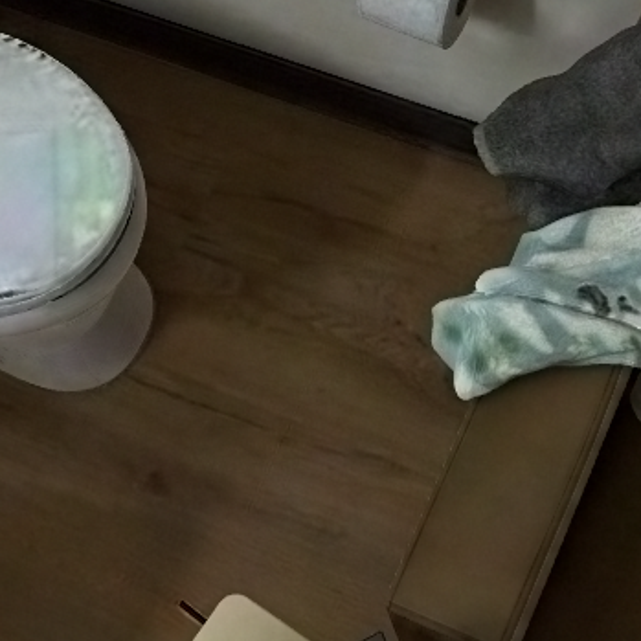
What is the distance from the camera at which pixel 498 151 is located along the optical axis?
1153 millimetres

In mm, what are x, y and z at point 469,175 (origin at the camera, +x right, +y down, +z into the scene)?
(220, -213, 1993)

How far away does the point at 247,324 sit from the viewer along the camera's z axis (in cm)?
194.3

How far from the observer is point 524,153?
3.748 feet

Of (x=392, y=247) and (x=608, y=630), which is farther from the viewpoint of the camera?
(x=392, y=247)

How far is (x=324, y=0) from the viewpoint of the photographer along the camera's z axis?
179.7cm

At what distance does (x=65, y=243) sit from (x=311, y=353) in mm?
514

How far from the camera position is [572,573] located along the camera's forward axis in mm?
1292

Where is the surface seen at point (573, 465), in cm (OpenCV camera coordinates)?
(20.7, 11.9, 108.5)

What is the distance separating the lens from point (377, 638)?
38.39 inches

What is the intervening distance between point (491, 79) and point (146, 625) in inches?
34.21

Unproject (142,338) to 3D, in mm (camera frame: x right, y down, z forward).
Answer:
(-262, 27, 1948)

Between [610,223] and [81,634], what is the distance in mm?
1014

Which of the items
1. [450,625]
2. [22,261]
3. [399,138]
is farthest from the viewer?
[399,138]

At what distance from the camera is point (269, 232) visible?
2.00 metres

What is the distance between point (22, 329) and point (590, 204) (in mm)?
717

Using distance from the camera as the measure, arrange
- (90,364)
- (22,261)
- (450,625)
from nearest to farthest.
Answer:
(450,625) → (22,261) → (90,364)

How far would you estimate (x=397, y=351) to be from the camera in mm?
1899

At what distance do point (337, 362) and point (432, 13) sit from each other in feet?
1.90

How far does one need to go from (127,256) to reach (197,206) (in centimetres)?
47.2

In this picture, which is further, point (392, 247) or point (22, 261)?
point (392, 247)

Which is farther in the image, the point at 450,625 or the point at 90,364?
the point at 90,364

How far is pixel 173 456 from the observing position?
73.93 inches
